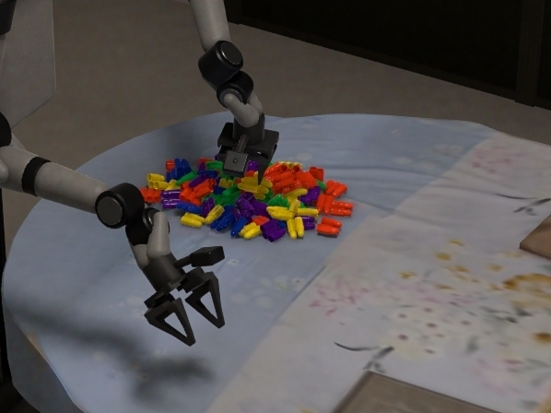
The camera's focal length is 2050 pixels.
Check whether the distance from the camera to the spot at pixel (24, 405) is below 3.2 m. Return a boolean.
False
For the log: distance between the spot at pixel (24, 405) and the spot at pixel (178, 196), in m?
~0.60 m.
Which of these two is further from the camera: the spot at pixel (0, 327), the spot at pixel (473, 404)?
The spot at pixel (0, 327).
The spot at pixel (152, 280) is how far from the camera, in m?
~3.28 m.
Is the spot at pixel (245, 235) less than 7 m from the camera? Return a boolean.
True
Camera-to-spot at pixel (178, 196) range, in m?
~3.85 m.
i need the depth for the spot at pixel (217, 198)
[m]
~3.84 m.
